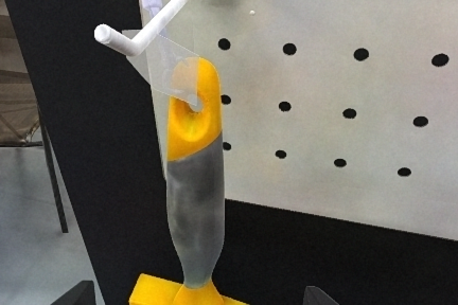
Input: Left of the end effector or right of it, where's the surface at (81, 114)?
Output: left
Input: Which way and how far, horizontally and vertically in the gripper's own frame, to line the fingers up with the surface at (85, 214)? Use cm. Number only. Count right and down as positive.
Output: -9.7, 11.5
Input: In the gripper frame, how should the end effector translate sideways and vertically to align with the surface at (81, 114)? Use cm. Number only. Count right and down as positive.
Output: -8.3, 1.5
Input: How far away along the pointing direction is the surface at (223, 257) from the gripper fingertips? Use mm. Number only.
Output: 204
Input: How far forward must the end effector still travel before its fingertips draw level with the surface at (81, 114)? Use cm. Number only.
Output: 19.2
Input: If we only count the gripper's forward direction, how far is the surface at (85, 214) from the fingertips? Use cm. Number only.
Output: 22.2
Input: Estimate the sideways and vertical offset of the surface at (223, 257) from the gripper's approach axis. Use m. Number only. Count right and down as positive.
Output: 0.020, 0.142
